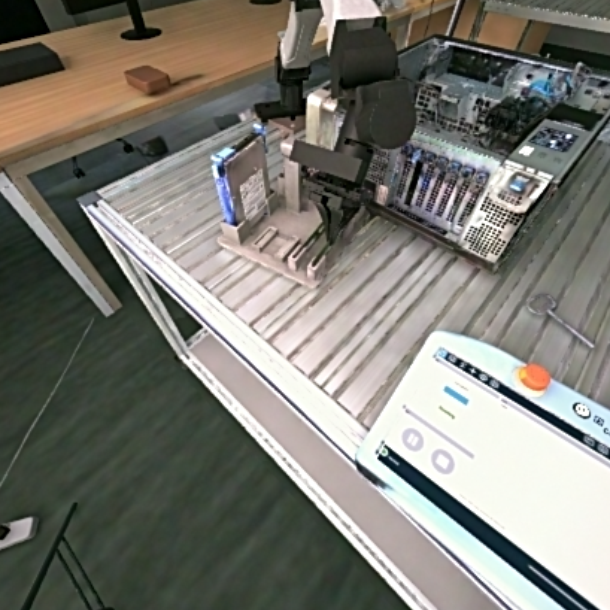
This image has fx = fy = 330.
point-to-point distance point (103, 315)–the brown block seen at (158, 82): 100.3cm.
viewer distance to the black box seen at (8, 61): 114.0cm.
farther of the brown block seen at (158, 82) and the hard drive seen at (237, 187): The brown block.
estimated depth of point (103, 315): 148.0cm.
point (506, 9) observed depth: 157.4cm.
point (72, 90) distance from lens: 113.3cm.
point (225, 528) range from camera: 104.5cm.
